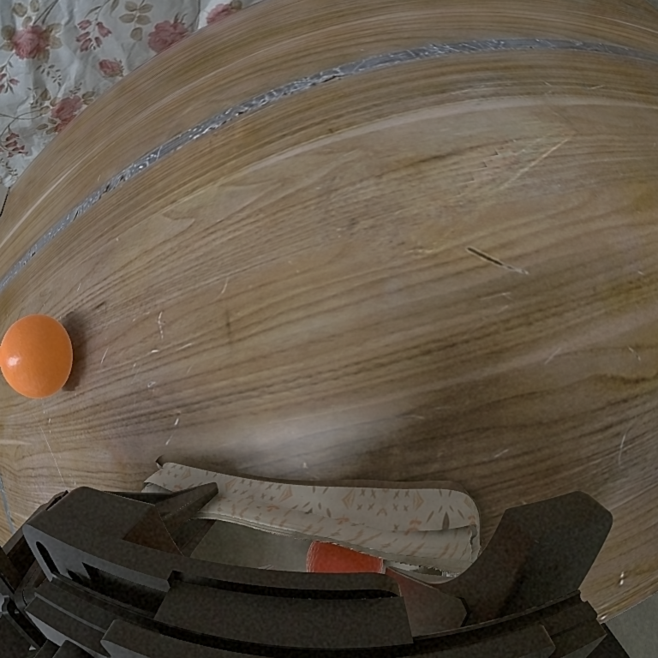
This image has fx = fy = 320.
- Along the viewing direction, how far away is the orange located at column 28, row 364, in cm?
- Close to 17.6 cm.
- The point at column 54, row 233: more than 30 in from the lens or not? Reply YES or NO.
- NO.
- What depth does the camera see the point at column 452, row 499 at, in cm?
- Looks like 14.2 cm.
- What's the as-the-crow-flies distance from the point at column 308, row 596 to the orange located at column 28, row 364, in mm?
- 277 mm
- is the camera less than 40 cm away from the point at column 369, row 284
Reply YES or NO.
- YES.
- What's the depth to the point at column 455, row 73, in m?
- Roughly 0.187 m from the viewpoint.
